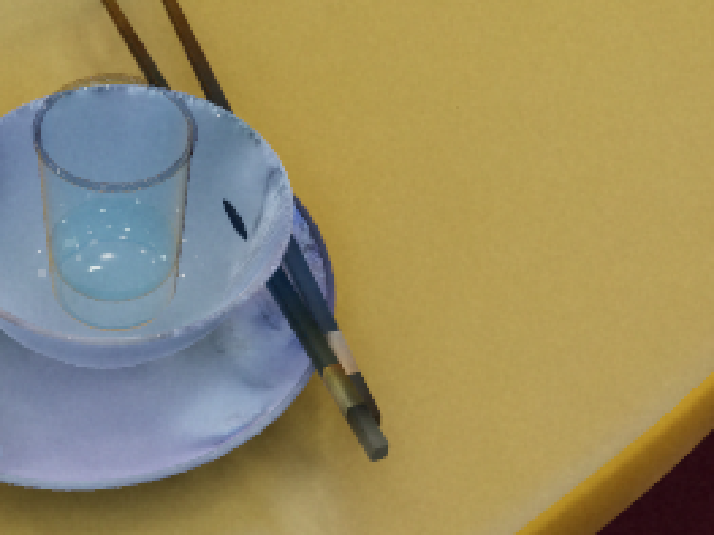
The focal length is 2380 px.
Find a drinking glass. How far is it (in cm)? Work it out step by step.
Pixel: (93, 218)
Edges: (115, 74), (115, 330)
Size in pixels = 330 - 74 = 256 px
Actual size ~ 8.3 cm
Distance = focal length * actual size / size in pixels = 2380 * 8.3 / 256 = 77.2 cm
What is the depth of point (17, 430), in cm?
75.4
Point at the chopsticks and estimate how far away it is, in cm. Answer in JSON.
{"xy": [299, 327], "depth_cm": 75.2}
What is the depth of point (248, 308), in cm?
79.4
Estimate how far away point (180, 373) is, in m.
0.78
